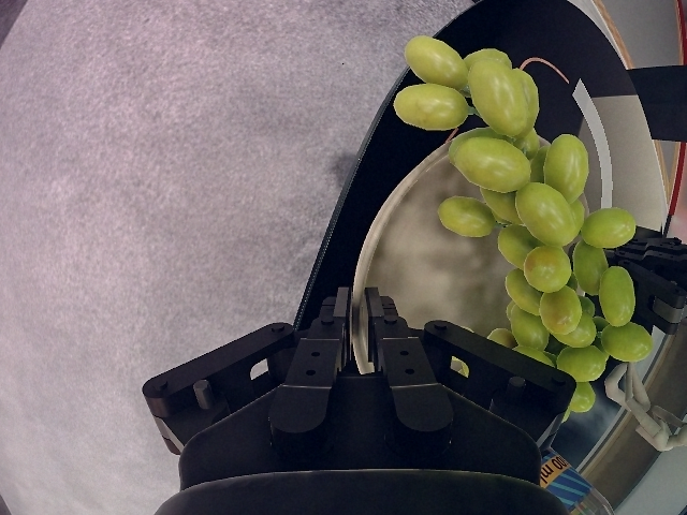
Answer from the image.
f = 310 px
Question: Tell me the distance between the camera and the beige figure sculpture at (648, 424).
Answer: 259 millimetres

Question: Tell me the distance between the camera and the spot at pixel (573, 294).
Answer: 108 millimetres

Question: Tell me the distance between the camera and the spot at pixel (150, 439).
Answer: 581 millimetres

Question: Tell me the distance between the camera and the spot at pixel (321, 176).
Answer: 542 millimetres

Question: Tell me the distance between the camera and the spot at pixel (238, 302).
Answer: 560 millimetres

